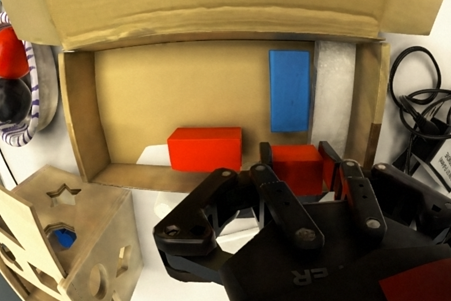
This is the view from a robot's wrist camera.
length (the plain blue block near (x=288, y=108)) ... 6.0 centimeters
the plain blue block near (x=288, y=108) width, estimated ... 2.9 centimeters
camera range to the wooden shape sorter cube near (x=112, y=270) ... 16.6 centimeters
